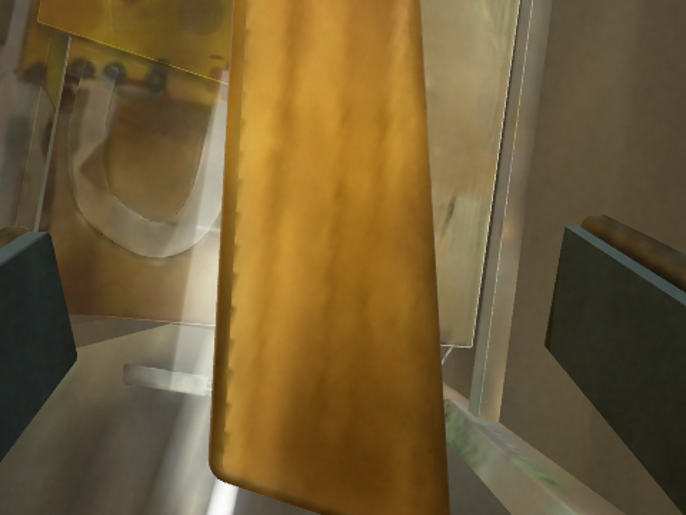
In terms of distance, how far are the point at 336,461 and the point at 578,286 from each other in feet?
0.15

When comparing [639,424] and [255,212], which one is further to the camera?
[255,212]

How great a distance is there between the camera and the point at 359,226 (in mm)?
83

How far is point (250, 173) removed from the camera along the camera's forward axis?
82 mm

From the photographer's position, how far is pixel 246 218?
8.2cm

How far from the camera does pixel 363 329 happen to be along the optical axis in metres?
0.08

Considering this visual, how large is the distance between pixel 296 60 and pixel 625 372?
66mm

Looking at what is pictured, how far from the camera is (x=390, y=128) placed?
8.4 cm

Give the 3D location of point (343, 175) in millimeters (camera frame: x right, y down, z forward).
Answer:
(0, -13, 83)

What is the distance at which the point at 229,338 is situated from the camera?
0.264 feet

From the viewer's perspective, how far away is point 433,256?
0.09 meters

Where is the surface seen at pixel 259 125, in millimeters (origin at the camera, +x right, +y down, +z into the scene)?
(-14, -22, 83)

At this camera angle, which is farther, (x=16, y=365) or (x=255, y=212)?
(x=255, y=212)

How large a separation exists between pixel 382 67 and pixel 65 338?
66 mm

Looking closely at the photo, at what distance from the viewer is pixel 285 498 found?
8.0 cm

